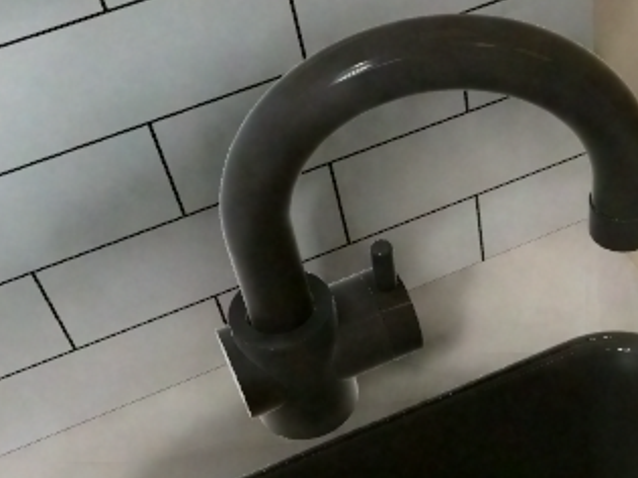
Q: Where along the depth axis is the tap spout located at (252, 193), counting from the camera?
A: ~306 mm.
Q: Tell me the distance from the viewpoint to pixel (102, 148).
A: ~329 mm.
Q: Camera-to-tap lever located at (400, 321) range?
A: ~355 mm.
